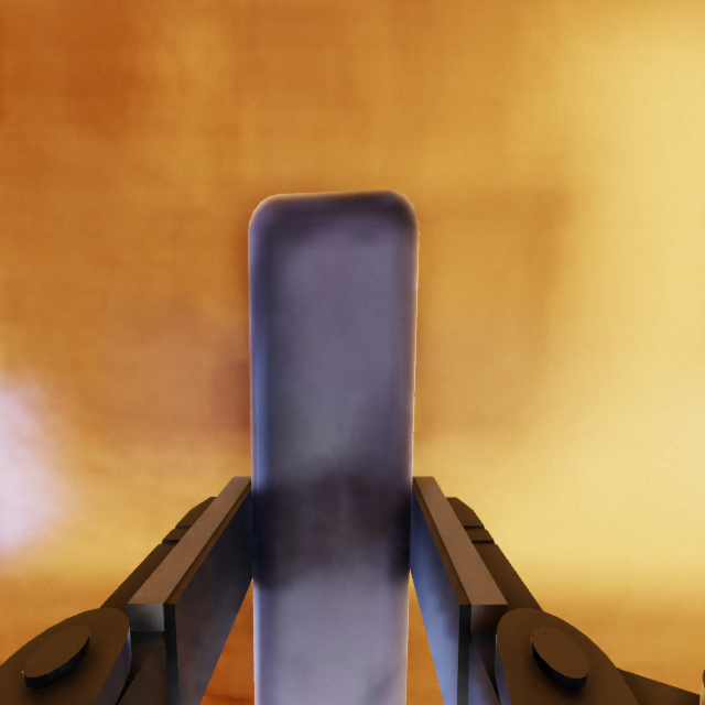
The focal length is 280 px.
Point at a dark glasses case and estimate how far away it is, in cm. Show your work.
Pixel: (322, 312)
Opposite edges: (251, 447), (413, 447)
Span in pixels = 413 - 251 = 162 px
Physical span: about 3.6 cm
Depth = focal length * physical span / span in pixels = 280 * 3.6 / 162 = 6.2 cm
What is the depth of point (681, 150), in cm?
9.0
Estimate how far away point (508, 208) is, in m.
0.093
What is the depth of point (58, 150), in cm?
9.4
